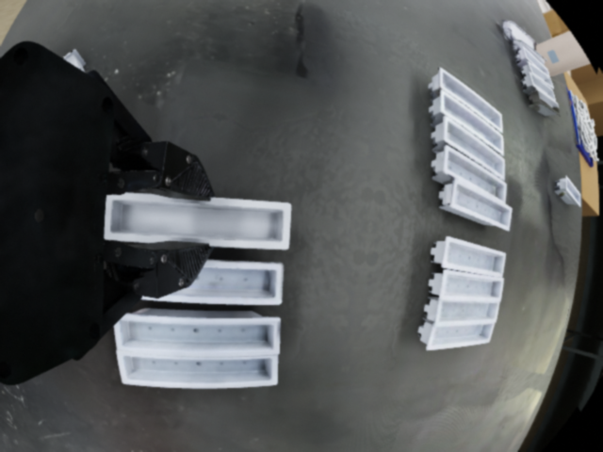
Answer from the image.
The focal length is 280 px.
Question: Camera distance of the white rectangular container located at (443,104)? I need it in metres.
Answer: 0.266 metres.

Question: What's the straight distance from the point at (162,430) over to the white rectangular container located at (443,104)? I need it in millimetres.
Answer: 481 millimetres.

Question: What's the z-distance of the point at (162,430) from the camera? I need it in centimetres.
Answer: 21.4 centimetres.

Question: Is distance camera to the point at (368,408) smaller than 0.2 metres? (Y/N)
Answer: N.

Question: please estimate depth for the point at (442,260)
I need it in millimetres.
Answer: 266 millimetres.

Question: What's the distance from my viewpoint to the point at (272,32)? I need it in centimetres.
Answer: 24.7 centimetres.

